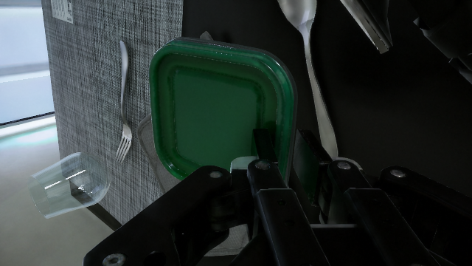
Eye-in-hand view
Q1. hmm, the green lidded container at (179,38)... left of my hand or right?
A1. left

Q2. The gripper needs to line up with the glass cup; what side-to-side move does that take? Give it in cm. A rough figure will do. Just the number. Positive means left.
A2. 26

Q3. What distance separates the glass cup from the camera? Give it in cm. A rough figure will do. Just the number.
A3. 50

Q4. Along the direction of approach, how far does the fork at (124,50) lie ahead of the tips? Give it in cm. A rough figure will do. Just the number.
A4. 30

